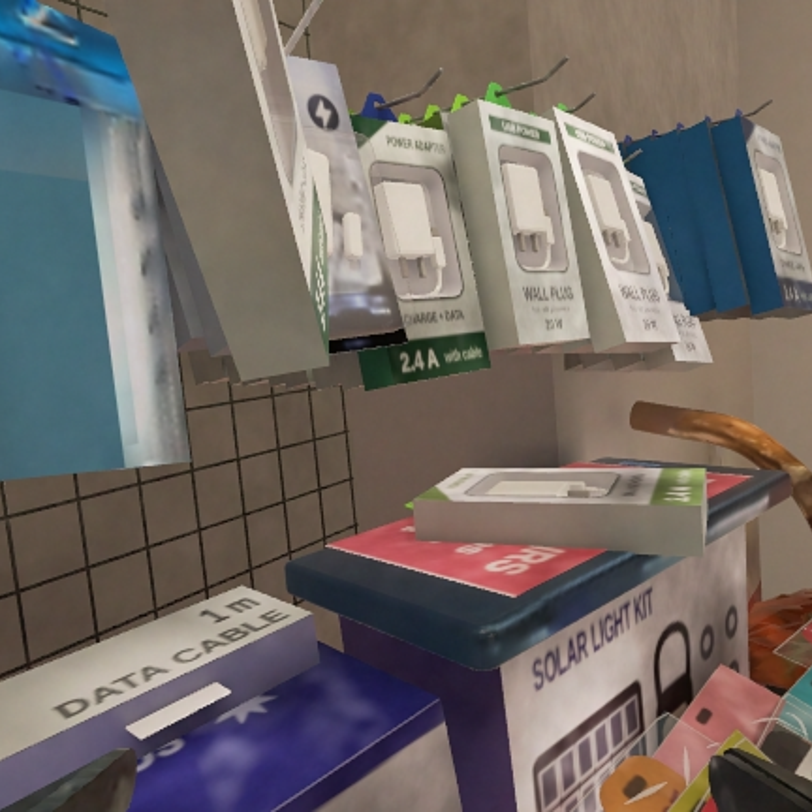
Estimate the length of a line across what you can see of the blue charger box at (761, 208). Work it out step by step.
True size ≈ 19.7 cm
Edges: (738, 109), (788, 319)
Apparent size = √((788 − 738)² + (319 − 109)²) = 216 px
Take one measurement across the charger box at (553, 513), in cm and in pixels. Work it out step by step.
True size ≈ 16.2 cm
Edges: (413, 513), (706, 513)
Apparent size = 706 − 413 = 293 px
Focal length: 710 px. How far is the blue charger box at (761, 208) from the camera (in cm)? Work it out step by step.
Depth = focal length × true size ÷ apparent size = 710 × 19.7 ÷ 216 = 64.8 cm
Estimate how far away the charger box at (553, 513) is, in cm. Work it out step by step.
Depth = focal length × true size ÷ apparent size = 710 × 16.2 ÷ 293 = 39.3 cm
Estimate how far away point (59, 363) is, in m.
0.303
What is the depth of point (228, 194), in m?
0.178
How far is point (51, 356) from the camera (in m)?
0.300
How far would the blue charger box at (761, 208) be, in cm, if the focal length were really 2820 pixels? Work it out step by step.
Depth = focal length × true size ÷ apparent size = 2820 × 19.7 ÷ 216 = 257.2 cm
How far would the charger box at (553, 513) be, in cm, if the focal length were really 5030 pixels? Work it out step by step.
Depth = focal length × true size ÷ apparent size = 5030 × 16.2 ÷ 293 = 278.1 cm
